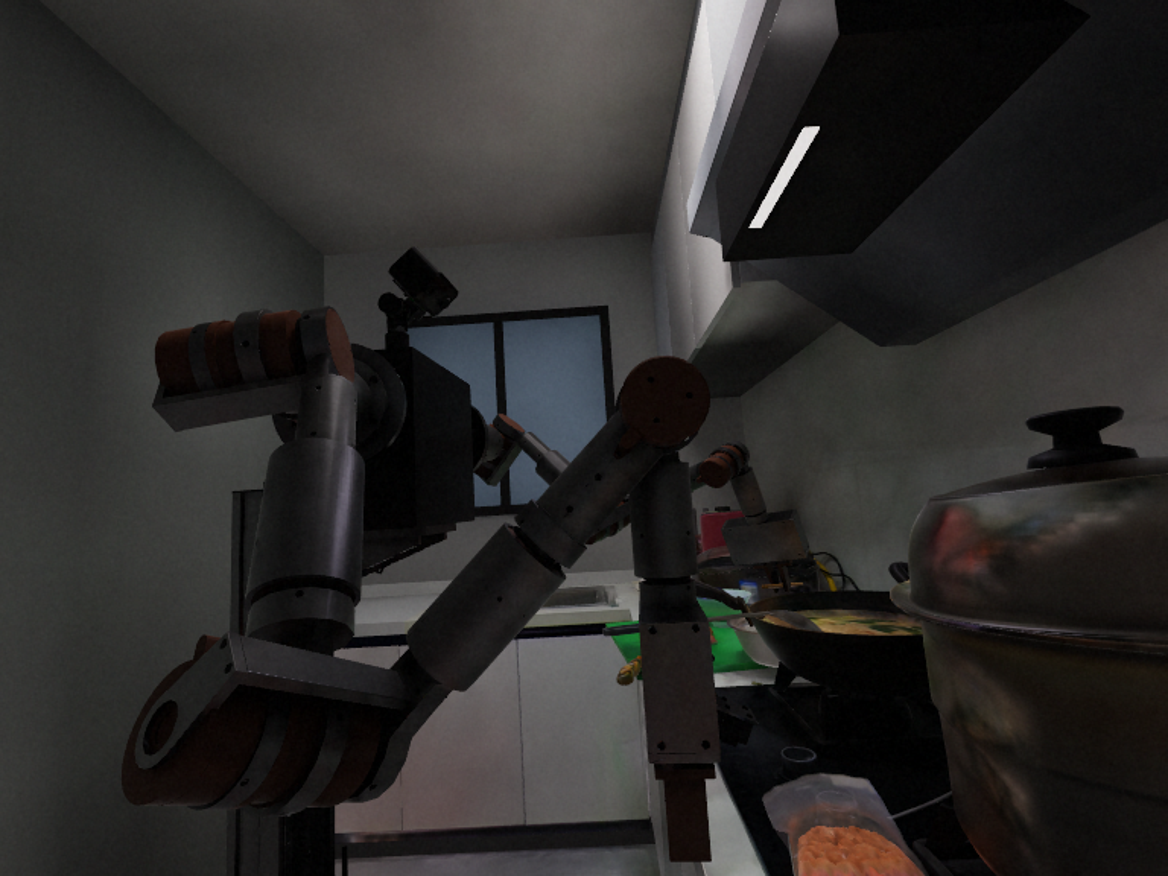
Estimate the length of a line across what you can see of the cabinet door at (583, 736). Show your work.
Actual span: about 58.2 cm
Endpoints: (579, 636), (587, 821)
Span in pixels = sqrt((587 - 579)^2 + (821 - 636)^2) = 185 px
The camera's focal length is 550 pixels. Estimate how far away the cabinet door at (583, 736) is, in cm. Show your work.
Depth = focal length * actual span / span in pixels = 550 * 58.2 / 185 = 173.0 cm
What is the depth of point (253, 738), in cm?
28.0
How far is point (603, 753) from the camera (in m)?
1.798
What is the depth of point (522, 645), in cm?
184.6
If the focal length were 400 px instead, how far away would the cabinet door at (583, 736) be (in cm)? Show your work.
Depth = focal length * actual span / span in pixels = 400 * 58.2 / 185 = 125.8 cm
